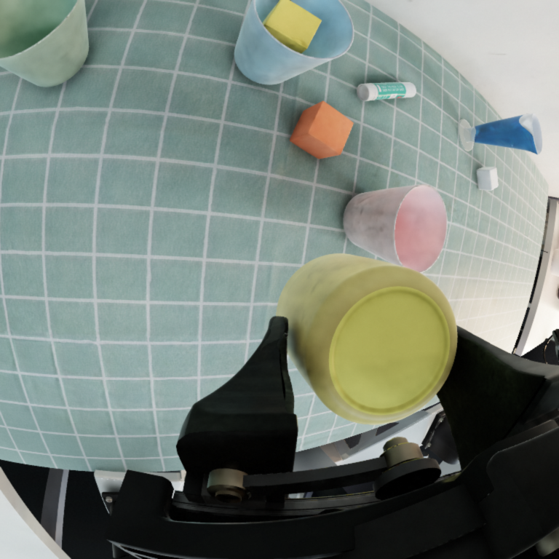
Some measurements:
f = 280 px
1. From the camera, how far is the pink cup near <392, 223>, in inches? Round it.
8 inches
2. Can you tell how far the white block near <490, 180> is from the camera, in inches? Round it.
13 inches
3. is the yellow cup near <353, 351> more distant from the lens than the orange block near <312, 132>
No
4. Where along the depth axis is the spot at <423, 191>, counting from the camera, in inches? Round it.
9 inches
5. How far does the spot at <298, 510> lie from the point of view of this shot, in inches? Round it.
2 inches
6. Guess how far the spot at <344, 448> is from the lens. Answer in inches. Round it.
22 inches
7. What's the distance between the pink cup near <392, 223> and the orange block near <312, 132>, in inches? Round it.
4 inches
